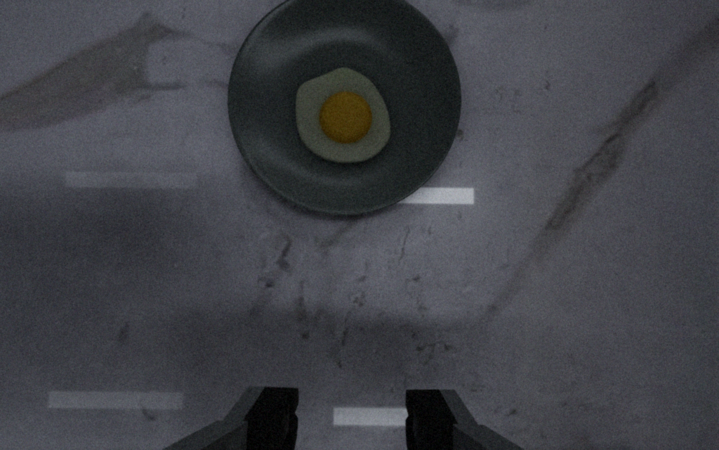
fingertip-to-point at (543,68) lateral offset - 16 centimetres to the right
the point at (533,67) vert. offset from the gripper axis, wrist cam - 20 centimetres up
vertical end effector jog to the point at (577,228) in wrist frame - 6 centimetres up
gripper-frame vertical shift to the point at (543,68) - 20 centimetres up
the point at (577,228) sideways correction - 19 centimetres to the right
lateral correction for the point at (533,67) - right
